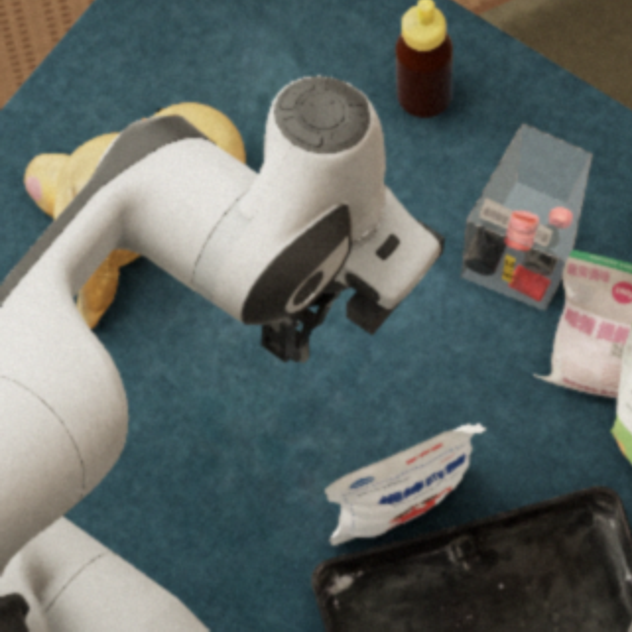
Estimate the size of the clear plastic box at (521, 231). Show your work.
Physical span ≈ 15.2 cm
Edges: (497, 291), (558, 140)
Span in pixels = √((558 − 497)² + (291 − 140)²) = 163 px
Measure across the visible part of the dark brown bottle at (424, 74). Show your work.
Physical span ≈ 5.3 cm
Edges: (396, 74), (452, 74)
Span in pixels = 452 − 396 = 56 px
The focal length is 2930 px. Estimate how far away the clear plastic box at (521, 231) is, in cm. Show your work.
Distance = focal length × physical span ÷ span in pixels = 2930 × 15.2 ÷ 163 = 273.2 cm
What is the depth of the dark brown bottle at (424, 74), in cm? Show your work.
Distance = focal length × physical span ÷ span in pixels = 2930 × 5.3 ÷ 56 = 277.3 cm
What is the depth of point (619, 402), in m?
2.622
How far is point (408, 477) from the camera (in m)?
2.524
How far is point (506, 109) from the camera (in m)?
2.824
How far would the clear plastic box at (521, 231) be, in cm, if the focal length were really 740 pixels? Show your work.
Distance = focal length × physical span ÷ span in pixels = 740 × 15.2 ÷ 163 = 69.0 cm
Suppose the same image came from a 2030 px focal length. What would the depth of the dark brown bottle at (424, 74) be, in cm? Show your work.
Distance = focal length × physical span ÷ span in pixels = 2030 × 5.3 ÷ 56 = 192.1 cm
